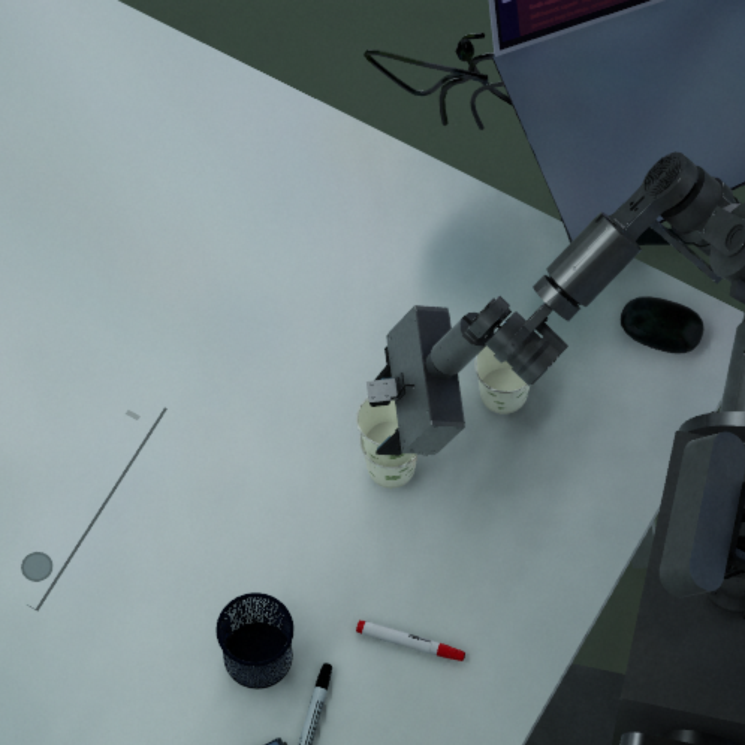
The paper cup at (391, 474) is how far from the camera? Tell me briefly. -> Around 4.13 metres.
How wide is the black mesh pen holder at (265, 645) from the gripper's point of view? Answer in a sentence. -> My estimate is 0.09 metres.
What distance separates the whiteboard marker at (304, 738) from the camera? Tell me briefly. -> Depth: 4.05 metres.
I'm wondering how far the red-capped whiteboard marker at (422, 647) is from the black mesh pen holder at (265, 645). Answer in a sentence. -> That's roughly 0.19 metres.
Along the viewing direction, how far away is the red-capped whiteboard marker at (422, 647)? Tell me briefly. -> Estimated at 4.09 metres.
